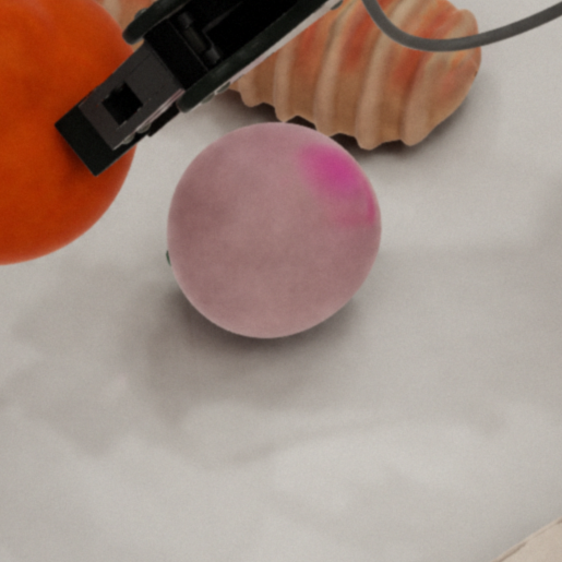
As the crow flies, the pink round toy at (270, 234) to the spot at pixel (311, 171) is 2.4 centimetres.
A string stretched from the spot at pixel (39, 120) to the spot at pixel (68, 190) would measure 2.2 centimetres.
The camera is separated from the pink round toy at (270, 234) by 78.0 centimetres.
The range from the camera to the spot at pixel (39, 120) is 71.0 centimetres.
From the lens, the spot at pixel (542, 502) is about 78.2 centimetres away.
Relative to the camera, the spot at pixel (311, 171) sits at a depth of 78.7 centimetres.
